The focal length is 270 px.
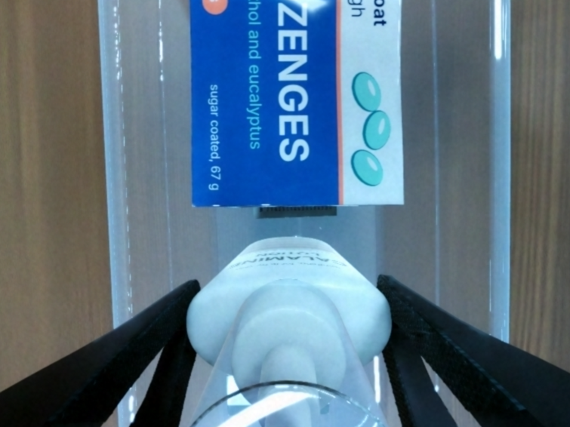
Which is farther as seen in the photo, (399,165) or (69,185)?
(69,185)

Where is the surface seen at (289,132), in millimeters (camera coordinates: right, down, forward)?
(2, -30, 102)

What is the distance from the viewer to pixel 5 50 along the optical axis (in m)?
0.186

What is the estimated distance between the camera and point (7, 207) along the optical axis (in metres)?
0.190

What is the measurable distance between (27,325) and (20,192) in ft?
0.308

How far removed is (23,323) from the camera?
0.193m

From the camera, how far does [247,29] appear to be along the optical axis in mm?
100

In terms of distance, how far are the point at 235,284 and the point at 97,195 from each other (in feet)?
0.543

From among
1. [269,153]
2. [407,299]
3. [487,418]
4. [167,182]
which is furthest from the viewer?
[167,182]

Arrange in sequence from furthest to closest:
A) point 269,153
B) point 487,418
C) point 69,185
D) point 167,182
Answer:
1. point 69,185
2. point 167,182
3. point 269,153
4. point 487,418

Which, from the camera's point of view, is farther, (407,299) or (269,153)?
(269,153)

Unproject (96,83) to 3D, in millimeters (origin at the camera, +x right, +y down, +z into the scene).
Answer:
(-129, -89, 187)

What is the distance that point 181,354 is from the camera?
0.269ft

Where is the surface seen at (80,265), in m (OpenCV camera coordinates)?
(-0.144, 0.036, 0.191)

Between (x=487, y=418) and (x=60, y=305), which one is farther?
(x=60, y=305)

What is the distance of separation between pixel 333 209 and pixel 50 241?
196 millimetres

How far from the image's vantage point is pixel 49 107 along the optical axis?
0.187m

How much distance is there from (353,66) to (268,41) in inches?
1.28

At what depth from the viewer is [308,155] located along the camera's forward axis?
102 mm

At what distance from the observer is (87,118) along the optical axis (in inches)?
7.38

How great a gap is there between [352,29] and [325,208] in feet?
0.295

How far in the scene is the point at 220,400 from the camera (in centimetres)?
3.3
